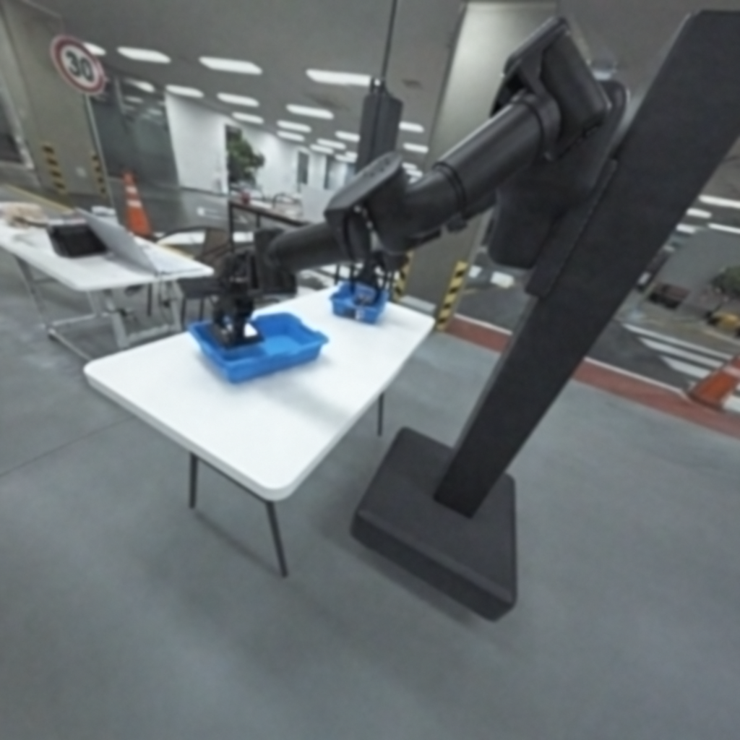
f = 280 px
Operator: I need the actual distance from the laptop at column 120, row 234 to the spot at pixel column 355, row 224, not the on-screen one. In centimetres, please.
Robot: 135.5
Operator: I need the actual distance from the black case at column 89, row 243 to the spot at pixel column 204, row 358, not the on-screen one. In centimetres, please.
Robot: 121.0
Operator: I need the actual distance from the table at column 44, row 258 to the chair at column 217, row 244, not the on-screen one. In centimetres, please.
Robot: 125.6
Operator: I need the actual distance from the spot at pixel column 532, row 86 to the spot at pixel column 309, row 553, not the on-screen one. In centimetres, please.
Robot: 141.5
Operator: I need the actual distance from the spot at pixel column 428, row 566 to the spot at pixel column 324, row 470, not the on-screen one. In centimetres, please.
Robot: 67.7
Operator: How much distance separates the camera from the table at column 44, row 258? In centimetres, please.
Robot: 123.2
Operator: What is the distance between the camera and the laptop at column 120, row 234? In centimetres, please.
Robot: 120.8
